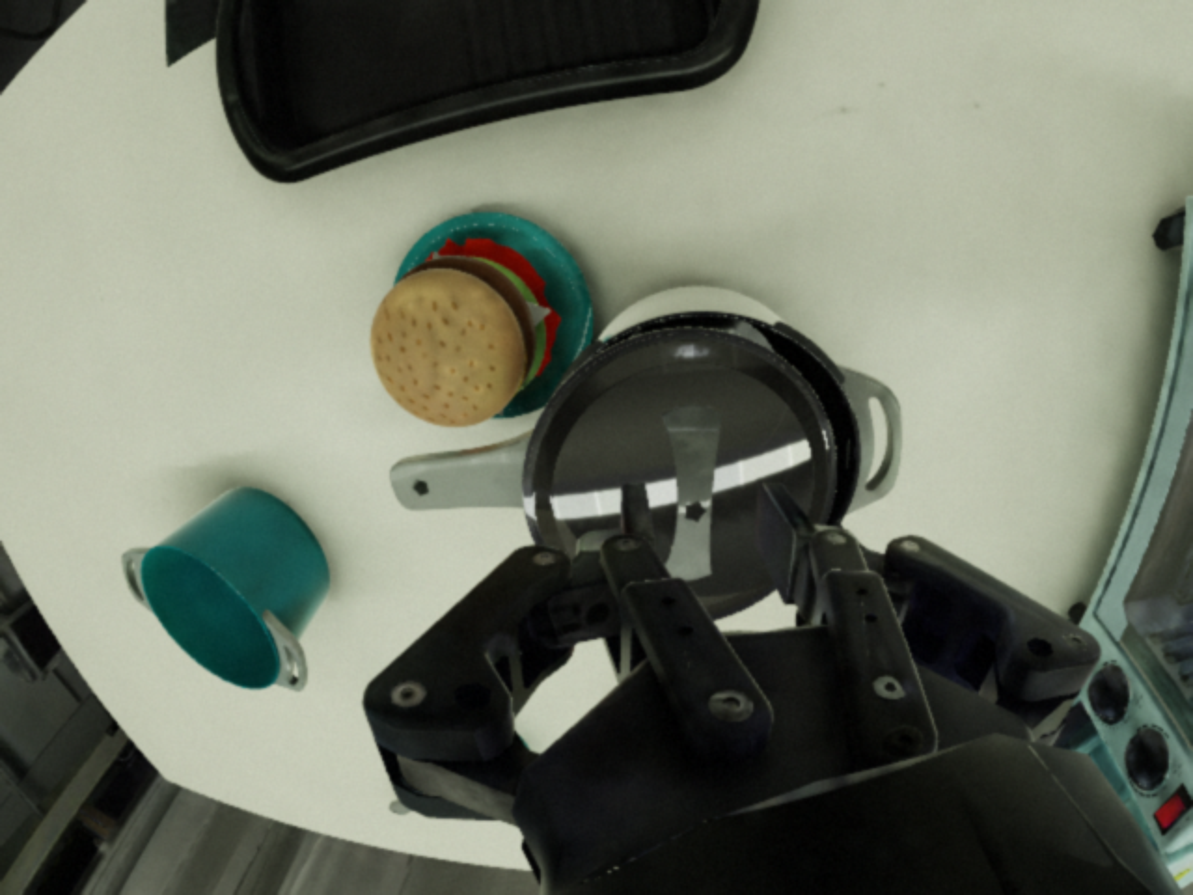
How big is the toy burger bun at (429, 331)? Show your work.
Actual size ≈ 6.3 cm
Edge pixels: (389, 291), (504, 406)
Size in pixels = √((504 − 389)² + (406 − 291)²) = 163 px
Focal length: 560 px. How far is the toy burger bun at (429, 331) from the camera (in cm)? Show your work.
Depth = focal length × actual size / size in pixels = 560 × 6.3 / 163 = 21.6 cm
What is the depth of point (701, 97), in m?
0.210
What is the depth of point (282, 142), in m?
0.218
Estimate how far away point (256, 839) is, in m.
0.737
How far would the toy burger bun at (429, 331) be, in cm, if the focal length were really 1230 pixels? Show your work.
Depth = focal length × actual size / size in pixels = 1230 × 6.3 / 163 = 47.5 cm
